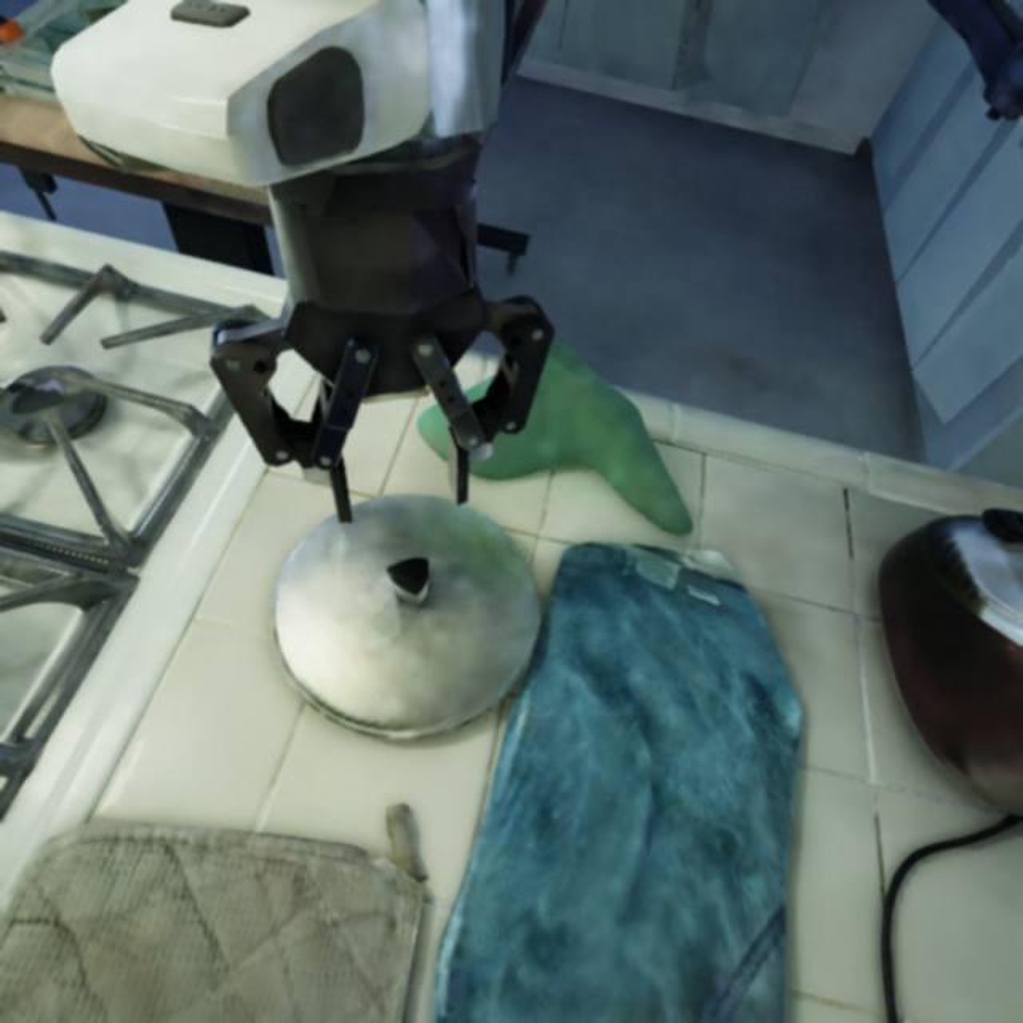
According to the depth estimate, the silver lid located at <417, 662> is 36.6 centimetres from the camera.
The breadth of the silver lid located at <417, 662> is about 15.5 centimetres.
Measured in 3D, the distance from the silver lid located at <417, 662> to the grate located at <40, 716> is 20.5 centimetres.
